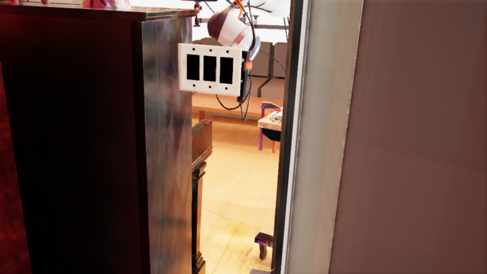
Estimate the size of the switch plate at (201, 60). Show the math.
Actual size ≈ 17.3 cm
Edge pixels: (177, 67), (241, 72)
Size in the image = sqrt((241 - 177)^2 + (72 - 67)^2) = 64 px
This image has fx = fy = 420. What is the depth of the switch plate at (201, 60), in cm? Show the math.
Depth = focal length * actual size / size in the image = 420 * 17.3 / 64 = 113.5 cm
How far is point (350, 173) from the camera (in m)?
1.05
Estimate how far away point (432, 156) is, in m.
0.98
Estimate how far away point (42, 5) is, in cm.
127.1
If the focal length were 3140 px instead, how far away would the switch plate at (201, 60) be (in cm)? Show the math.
Depth = focal length * actual size / size in the image = 3140 * 17.3 / 64 = 848.8 cm
